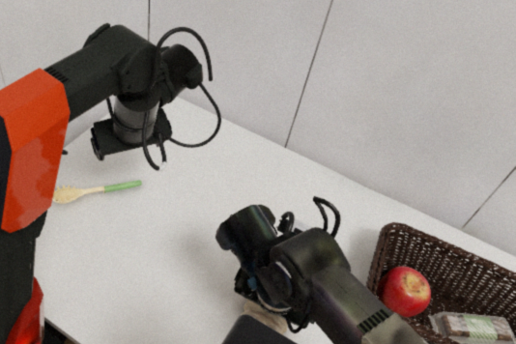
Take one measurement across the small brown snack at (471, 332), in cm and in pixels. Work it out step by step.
Actual size ≈ 4.7 cm
Endpoints: (470, 343), (474, 314)
Size in the image = √((474 - 470)² + (343 - 314)²) = 29 px
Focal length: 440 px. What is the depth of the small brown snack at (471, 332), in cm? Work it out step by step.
Distance from the camera = focal length · actual size / size in the image = 440 · 4.7 / 29 = 71.3 cm
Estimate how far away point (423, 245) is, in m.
0.77
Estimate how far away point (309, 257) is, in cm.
43.1
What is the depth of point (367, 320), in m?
0.38
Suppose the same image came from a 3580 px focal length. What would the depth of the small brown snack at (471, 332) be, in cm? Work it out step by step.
Distance from the camera = focal length · actual size / size in the image = 3580 · 4.7 / 29 = 580.2 cm
